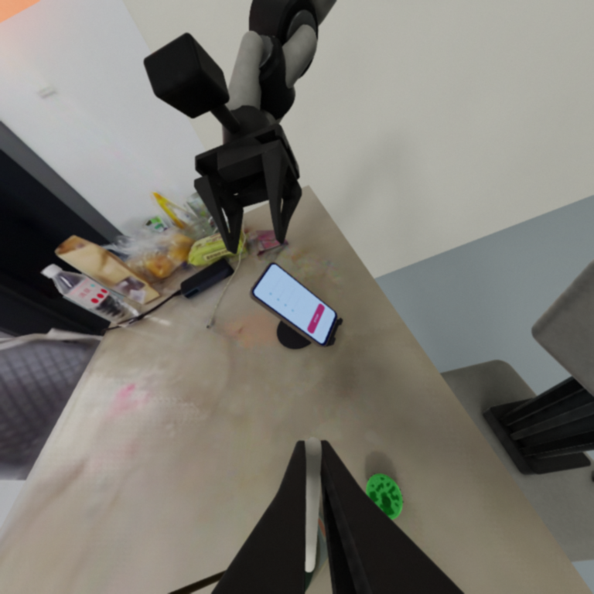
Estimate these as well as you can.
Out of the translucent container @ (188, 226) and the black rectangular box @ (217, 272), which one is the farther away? the translucent container
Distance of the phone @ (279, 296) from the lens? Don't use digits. three hundred fifty-eight millimetres
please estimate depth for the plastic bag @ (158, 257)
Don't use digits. seven hundred thirty-one millimetres
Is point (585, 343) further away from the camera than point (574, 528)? no
